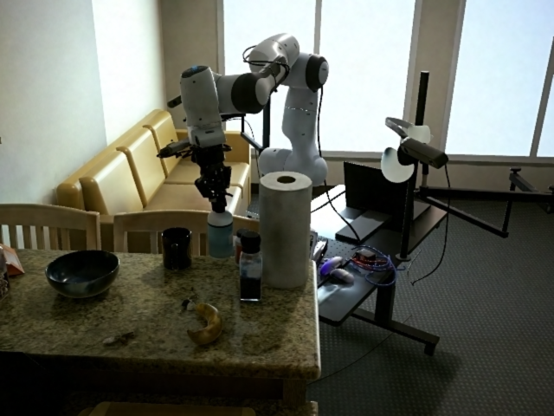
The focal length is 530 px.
**Question:** i need the depth for the dark blue bowl at column 63, row 272
Report lengths in metres. Use a full sentence.
**Answer:** The dark blue bowl at column 63, row 272 lies at roughly 1.42m from the camera.

**Question:** Tell me how far into the scene the banana at column 202, row 334 sits, measured from the camera. Report lengths in metres. Use a full sentence.
**Answer:** The depth of the banana at column 202, row 334 is 1.17m.

**Question:** What's the depth of the spot at pixel column 357, row 389 in this frame in metres? Use a full sentence.
**Answer:** From where the picture was taken, the spot at pixel column 357, row 389 is about 2.48m away.

**Question:** Guess how far the spot at pixel column 209, row 328 is from the lens. Report lengths in metres. Use a full sentence.
**Answer:** From where the picture was taken, the spot at pixel column 209, row 328 is about 1.19m away.

**Question:** Along the optical axis, what's the offset from the black mug at column 170, row 245 to the wooden chair at column 29, row 211 in metres? Use a full sentence.
**Answer:** Taking the black mug at column 170, row 245 as the reference, the wooden chair at column 29, row 211 is farther away by 0.26m.

**Question:** Next: depth of the white paper roll at column 293, row 250 minus depth of the spot at pixel column 113, row 362. Report lengths in metres. Use a full sentence.
**Answer:** Relative to the spot at pixel column 113, row 362, the white paper roll at column 293, row 250 is further back by 0.24m.

**Question:** what depth is the spot at pixel column 9, row 21 at
Report lengths in metres. Use a full sentence.
**Answer:** The spot at pixel column 9, row 21 sits 2.08m from the camera.

